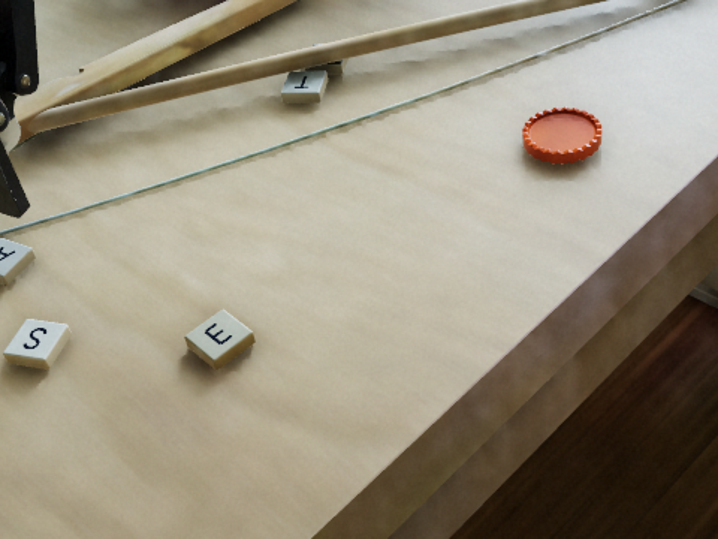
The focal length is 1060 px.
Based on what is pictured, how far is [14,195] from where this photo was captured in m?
0.422

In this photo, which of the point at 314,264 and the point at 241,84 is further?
the point at 241,84

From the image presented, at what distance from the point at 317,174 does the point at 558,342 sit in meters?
0.132

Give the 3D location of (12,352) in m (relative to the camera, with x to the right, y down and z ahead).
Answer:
(-0.131, 0.031, 0.398)

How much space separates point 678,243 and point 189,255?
20.3cm

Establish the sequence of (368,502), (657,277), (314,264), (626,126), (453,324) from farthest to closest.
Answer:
(657,277) → (626,126) → (314,264) → (453,324) → (368,502)

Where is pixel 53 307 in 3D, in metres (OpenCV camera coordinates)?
(-0.123, 0.015, 0.423)

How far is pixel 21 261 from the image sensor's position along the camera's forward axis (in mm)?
439

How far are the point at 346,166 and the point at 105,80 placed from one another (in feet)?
0.446

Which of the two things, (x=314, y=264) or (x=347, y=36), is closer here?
(x=314, y=264)

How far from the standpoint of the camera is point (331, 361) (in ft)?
1.255

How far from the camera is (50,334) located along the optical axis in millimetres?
402

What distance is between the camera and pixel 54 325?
0.406m

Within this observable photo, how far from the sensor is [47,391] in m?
0.390

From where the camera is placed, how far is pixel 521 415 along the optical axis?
44.6 centimetres

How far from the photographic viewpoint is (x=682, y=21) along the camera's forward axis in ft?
1.680

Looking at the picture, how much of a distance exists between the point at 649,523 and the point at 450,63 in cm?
79.2
